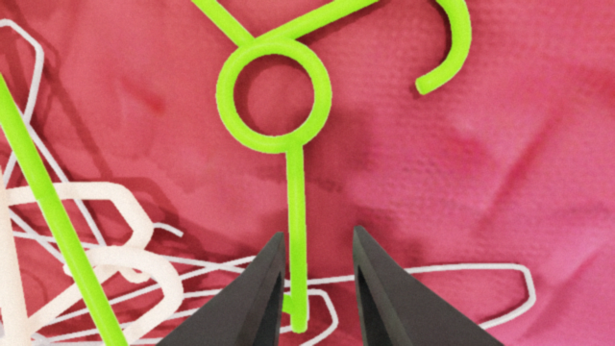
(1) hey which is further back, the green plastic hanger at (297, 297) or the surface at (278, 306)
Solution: the green plastic hanger at (297, 297)
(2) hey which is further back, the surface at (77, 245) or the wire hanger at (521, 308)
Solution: the wire hanger at (521, 308)
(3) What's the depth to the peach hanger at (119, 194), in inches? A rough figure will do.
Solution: about 5 in
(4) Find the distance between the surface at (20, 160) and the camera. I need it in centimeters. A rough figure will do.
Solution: about 12 cm
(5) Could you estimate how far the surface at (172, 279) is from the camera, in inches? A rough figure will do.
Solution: about 5 in
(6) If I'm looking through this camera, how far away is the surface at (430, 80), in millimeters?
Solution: about 120 mm
